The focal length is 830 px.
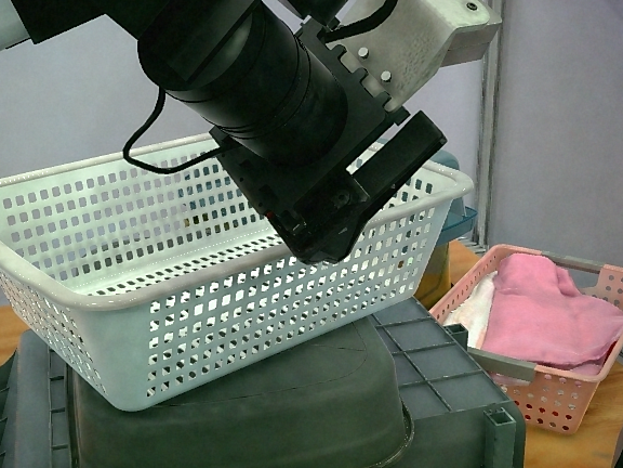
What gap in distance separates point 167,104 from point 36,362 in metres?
0.562

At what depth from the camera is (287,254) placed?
524mm

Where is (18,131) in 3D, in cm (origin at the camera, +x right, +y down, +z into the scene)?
(-40.7, -14.2, 113.8)

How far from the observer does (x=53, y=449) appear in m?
0.607

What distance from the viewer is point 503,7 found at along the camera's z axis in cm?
129.7

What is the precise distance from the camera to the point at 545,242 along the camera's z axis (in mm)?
1300

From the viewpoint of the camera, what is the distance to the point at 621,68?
1.089 m

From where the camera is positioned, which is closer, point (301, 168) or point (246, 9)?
point (246, 9)

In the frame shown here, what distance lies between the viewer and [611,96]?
111.4 centimetres

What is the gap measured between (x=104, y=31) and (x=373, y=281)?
680 mm

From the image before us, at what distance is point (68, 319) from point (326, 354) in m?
0.192

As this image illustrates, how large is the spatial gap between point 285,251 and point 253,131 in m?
0.153

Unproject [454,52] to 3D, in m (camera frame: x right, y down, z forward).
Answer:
(0.072, -0.091, 0.419)

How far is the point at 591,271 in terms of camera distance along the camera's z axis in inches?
43.34

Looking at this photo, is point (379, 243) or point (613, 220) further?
point (613, 220)

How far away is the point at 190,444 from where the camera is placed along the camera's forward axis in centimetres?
53.7

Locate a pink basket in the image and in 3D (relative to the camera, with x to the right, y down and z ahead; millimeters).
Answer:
[560, 421], at (262, 198, 881)

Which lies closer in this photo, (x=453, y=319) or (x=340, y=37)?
(x=340, y=37)
